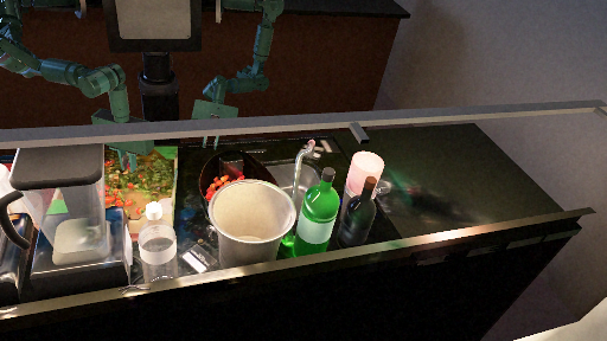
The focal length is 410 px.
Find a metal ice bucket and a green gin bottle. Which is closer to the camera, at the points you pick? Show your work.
Metal ice bucket: pixel (267, 211), depth: about 119.2 cm
Green gin bottle: pixel (320, 211), depth: about 107.6 cm
Compare the depths: 107.6 < 119.2
Answer: green gin bottle
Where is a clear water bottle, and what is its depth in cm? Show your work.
Position in the image: (153, 263)
Opposite edges: (140, 252), (176, 246)
Apparent span = sqrt((176 - 140)^2 + (252 - 246)^2) = 36 px
Physical span: about 8.0 cm
Depth = focal length * physical span / apparent span = 410 * 8.0 / 36 = 91.1 cm
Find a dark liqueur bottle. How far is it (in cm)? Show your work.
Position in the image: (359, 226)
Opposite edges: (345, 208), (374, 217)
Apparent span = sqrt((374 - 345)^2 + (217 - 208)^2) = 30 px
Physical span: about 8.8 cm
Depth = focal length * physical span / apparent span = 410 * 8.8 / 30 = 120.3 cm
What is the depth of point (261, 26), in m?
1.648
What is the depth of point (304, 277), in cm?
118.8
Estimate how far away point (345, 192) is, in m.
1.286
